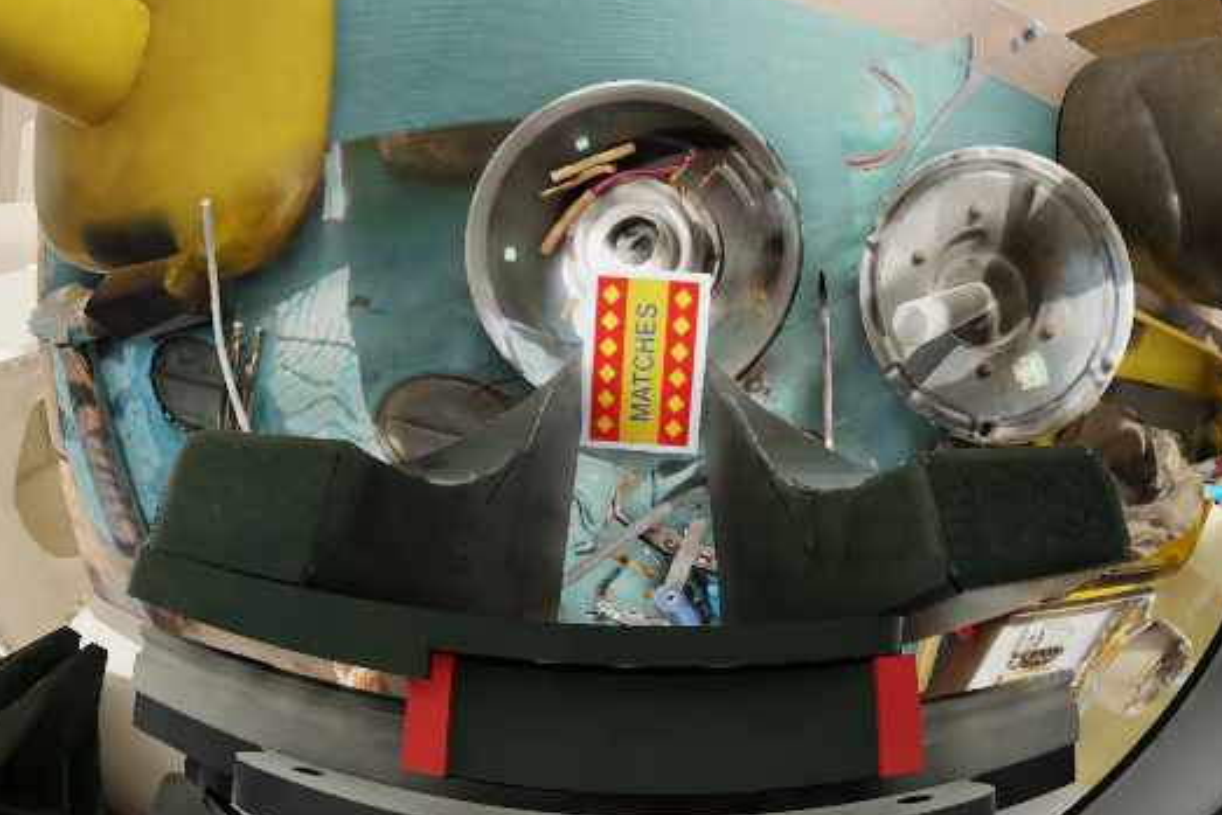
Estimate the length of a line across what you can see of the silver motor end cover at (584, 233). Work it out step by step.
Real size ≈ 13.6 cm
Edges: (465, 236), (803, 228)
Size in the image = √((803 - 465)² + (236 - 228)²) = 338 px
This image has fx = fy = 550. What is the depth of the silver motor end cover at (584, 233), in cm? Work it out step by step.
Depth = focal length × real size / size in the image = 550 × 13.6 / 338 = 22.1 cm
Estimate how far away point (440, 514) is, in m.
0.054
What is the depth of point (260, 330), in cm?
22.4
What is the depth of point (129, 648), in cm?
91.9
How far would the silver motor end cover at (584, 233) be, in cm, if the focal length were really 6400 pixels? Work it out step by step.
Depth = focal length × real size / size in the image = 6400 × 13.6 / 338 = 257.5 cm
